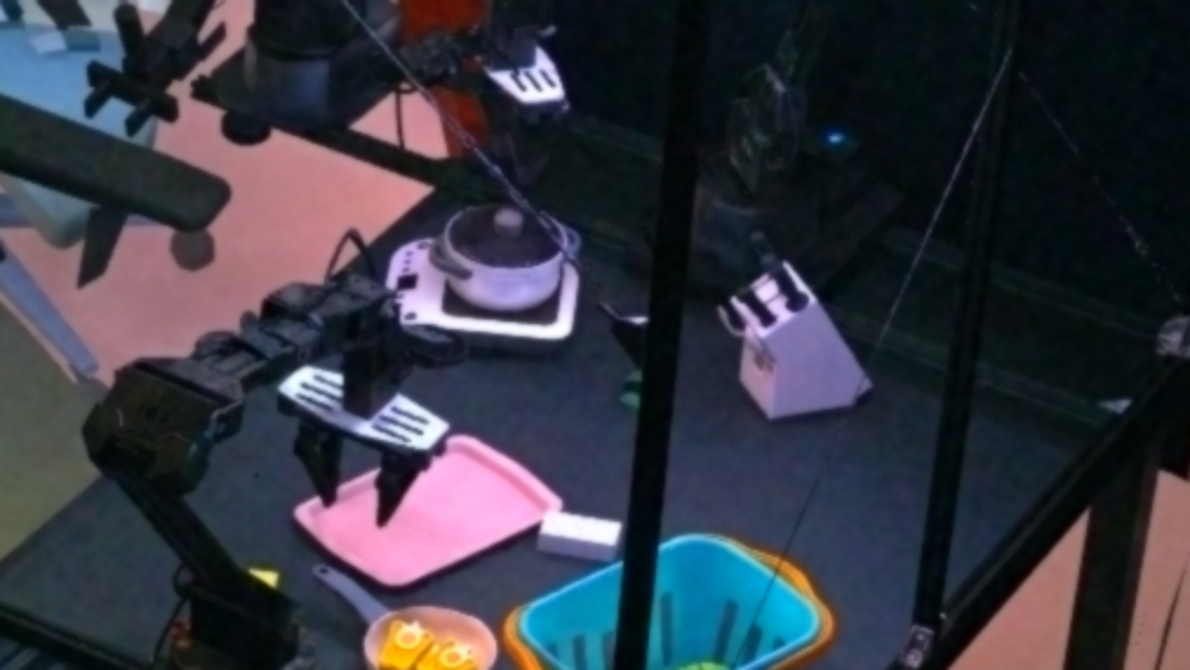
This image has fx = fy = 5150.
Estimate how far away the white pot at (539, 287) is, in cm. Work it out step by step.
Real size ≈ 12.6 cm
Edges: (430, 246), (552, 291)
Size in the image = sqrt((552 - 430)^2 + (291 - 246)^2) = 130 px
Depth = focal length * real size / size in the image = 5150 * 12.6 / 130 = 499.2 cm
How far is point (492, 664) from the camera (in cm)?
454.0
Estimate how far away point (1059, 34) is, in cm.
496.6
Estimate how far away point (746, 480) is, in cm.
484.5
